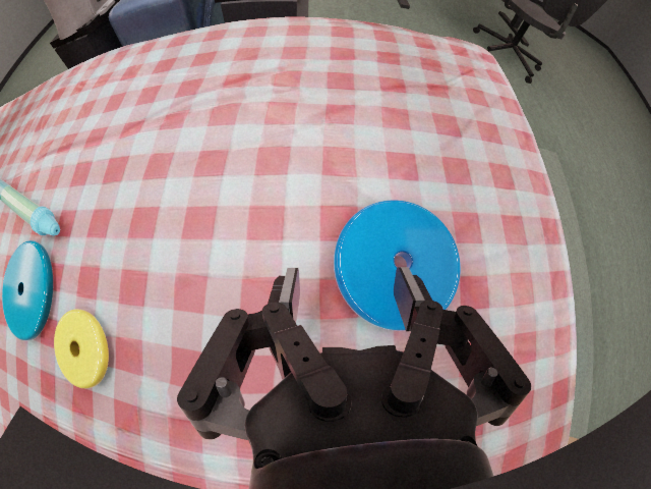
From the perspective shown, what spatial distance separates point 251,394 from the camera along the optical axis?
19.2 cm

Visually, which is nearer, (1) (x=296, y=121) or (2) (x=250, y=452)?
(2) (x=250, y=452)

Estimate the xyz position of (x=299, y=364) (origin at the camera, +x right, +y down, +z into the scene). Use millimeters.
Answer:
(-9, 43, 95)

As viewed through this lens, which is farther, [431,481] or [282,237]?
[282,237]

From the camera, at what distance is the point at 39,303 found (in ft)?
0.59

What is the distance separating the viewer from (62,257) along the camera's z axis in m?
0.21

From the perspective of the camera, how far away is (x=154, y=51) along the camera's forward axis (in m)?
0.30

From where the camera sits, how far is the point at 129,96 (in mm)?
271

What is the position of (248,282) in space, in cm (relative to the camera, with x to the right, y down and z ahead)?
(-6.1, 3.1, 21.7)

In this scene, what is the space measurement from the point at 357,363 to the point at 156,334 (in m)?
0.19

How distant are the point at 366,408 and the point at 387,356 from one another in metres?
0.03

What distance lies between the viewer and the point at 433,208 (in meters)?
0.24

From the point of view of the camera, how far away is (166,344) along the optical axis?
0.649 ft

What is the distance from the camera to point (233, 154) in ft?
0.82

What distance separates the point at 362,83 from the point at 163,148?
9.19 inches

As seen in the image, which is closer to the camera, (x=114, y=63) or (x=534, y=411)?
(x=534, y=411)

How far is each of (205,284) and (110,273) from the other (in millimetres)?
106
